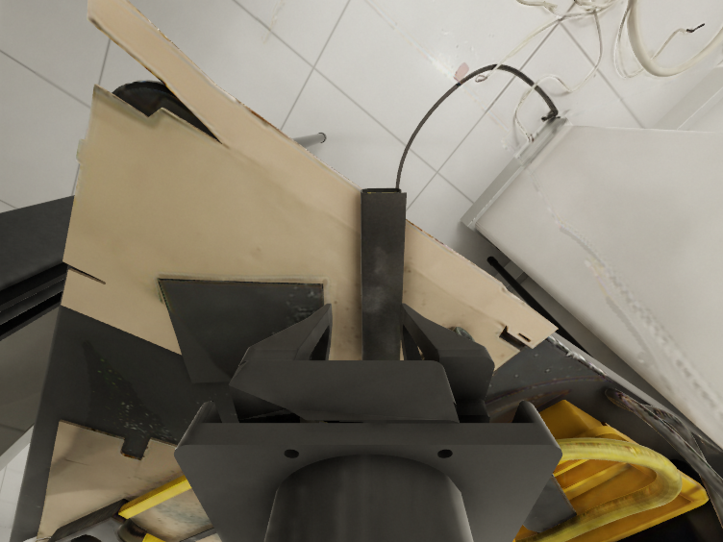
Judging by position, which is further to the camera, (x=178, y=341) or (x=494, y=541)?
(x=178, y=341)

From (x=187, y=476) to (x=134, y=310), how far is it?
0.181 m

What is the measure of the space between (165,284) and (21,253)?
1.157 feet

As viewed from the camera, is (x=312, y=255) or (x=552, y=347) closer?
(x=312, y=255)

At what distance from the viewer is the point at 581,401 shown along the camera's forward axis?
260 millimetres

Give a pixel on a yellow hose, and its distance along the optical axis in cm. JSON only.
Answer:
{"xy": [665, 489], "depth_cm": 22.3}

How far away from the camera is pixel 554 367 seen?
24.0 centimetres

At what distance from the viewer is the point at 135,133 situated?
153 mm

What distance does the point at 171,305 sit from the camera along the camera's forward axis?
0.204 m

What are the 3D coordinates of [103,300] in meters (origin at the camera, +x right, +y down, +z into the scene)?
(-0.189, 0.022, 0.204)

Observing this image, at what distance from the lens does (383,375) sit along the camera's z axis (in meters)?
0.090

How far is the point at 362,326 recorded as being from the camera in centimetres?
19.8

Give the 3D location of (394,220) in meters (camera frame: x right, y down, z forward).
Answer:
(0.019, -0.029, 0.159)

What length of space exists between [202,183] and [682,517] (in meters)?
0.526

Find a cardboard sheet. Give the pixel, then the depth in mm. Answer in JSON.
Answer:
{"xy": [255, 184], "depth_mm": 166}

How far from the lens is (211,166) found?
0.529 ft

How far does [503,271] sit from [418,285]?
0.774 meters

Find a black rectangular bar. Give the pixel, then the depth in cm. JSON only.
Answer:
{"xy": [383, 203], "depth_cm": 15.5}

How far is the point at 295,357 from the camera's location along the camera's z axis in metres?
0.096

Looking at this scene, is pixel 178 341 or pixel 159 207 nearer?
pixel 159 207
